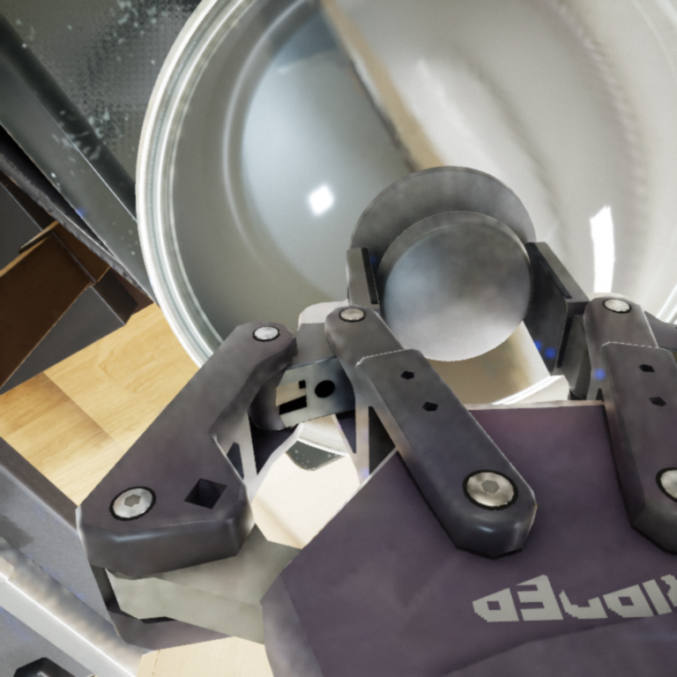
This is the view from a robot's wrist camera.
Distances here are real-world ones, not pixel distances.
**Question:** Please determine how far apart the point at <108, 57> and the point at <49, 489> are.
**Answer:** 381 millimeters or so.

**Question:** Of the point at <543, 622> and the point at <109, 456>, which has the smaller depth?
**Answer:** The nearer one is the point at <543, 622>.

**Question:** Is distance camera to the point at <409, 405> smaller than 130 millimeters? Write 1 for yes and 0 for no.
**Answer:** 1

